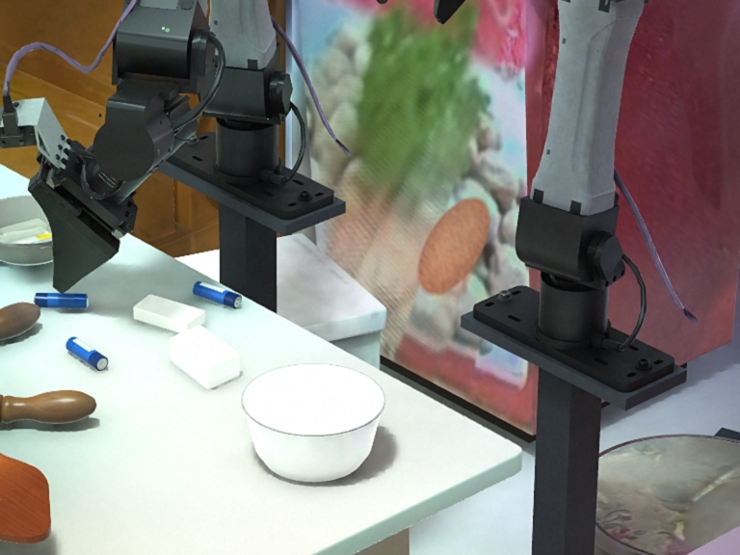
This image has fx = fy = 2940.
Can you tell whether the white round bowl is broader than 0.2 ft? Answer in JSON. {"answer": true}
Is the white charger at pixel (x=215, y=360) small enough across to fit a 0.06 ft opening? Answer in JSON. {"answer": false}
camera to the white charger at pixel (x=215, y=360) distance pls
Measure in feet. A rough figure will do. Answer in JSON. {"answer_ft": 9}
